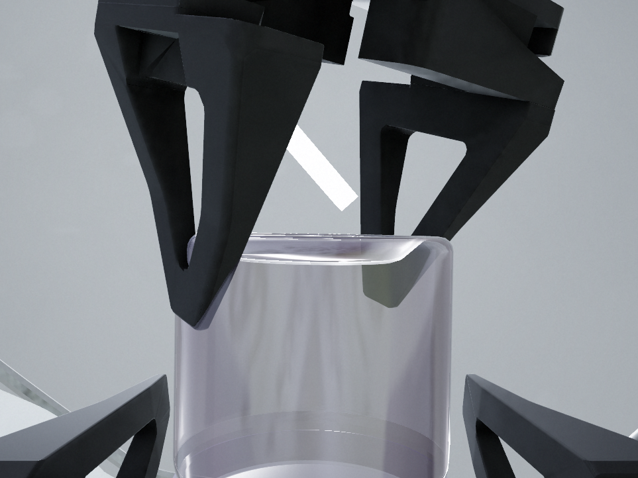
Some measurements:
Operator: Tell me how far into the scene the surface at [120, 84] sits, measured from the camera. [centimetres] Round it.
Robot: 15 cm
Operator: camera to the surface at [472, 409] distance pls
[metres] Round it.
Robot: 0.17 m
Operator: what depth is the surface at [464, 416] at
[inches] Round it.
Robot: 7 in
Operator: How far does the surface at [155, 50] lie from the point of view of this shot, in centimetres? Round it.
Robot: 14 cm
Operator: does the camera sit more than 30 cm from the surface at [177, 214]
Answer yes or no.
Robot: no
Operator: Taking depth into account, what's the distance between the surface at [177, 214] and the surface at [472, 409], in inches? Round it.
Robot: 4 in
